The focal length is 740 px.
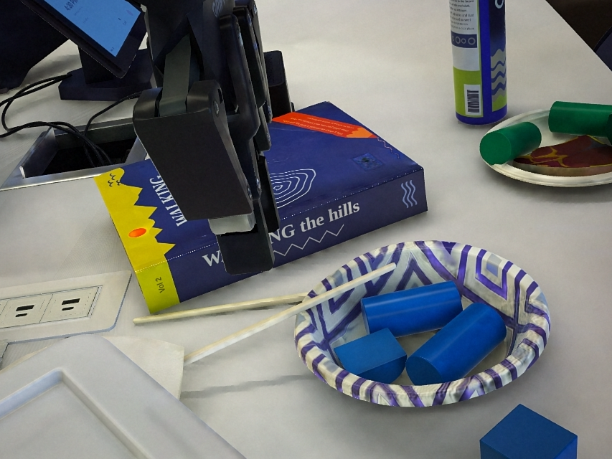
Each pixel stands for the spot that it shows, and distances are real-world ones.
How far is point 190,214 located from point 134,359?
203mm

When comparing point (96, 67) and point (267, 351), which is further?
point (96, 67)

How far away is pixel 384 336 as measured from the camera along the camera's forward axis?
0.458 metres

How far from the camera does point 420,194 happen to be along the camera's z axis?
60.7cm

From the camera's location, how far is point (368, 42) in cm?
102.7

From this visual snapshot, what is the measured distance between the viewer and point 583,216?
0.574 metres

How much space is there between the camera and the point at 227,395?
465mm

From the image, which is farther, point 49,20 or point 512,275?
point 49,20

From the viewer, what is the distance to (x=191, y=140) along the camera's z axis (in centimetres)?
24.3

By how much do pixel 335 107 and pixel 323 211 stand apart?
18.4cm

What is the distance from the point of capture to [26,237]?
694 mm

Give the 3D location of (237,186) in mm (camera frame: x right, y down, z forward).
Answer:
(-25, -16, 265)

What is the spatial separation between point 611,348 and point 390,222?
209mm

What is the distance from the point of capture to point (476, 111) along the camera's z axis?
731mm

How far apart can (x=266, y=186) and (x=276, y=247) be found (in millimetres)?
233

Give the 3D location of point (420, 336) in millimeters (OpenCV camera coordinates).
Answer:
(74, 69, 481)

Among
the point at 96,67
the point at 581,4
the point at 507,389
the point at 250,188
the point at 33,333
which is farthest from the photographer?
the point at 581,4
